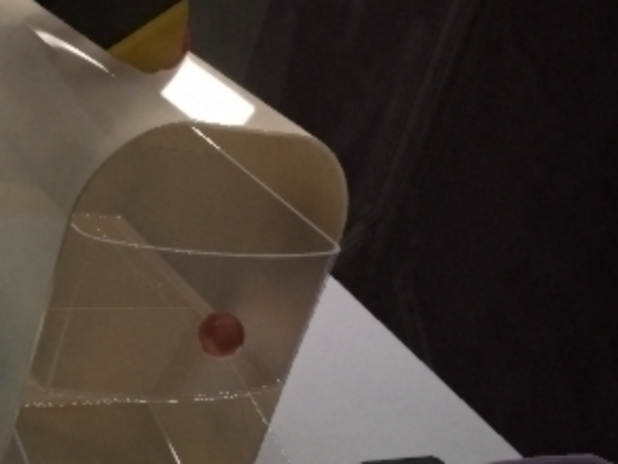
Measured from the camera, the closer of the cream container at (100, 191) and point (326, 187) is point (326, 187).
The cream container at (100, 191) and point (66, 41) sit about 13 cm from each other.
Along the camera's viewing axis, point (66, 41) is 49 cm out.
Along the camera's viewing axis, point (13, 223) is 46 cm out.
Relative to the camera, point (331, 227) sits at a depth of 50 cm.
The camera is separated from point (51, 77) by 47 cm.
